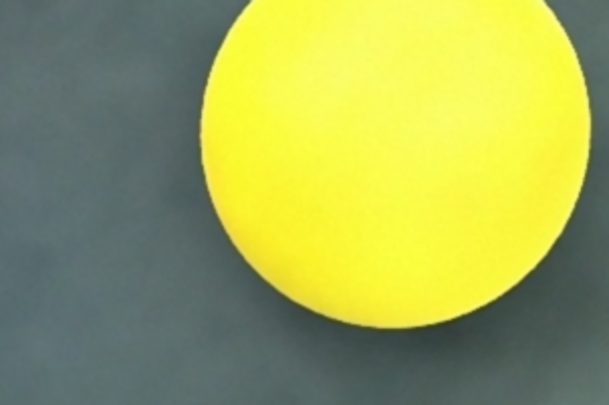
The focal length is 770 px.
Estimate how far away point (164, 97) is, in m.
0.141
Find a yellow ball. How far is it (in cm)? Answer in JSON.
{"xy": [412, 194], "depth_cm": 8.0}
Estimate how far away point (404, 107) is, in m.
0.078
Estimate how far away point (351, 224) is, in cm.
8.2
